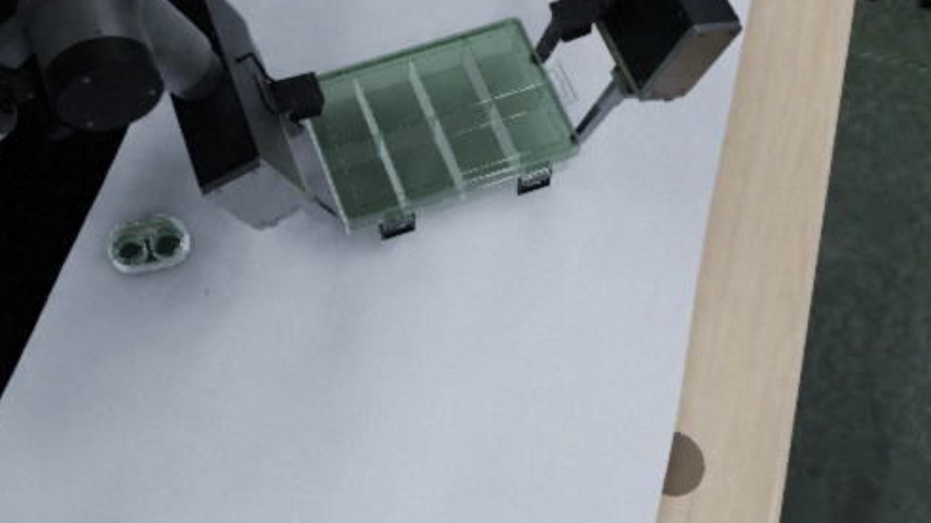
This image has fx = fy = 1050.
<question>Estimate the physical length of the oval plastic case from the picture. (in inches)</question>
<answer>2.5</answer>
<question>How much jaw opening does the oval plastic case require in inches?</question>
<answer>1.7</answer>
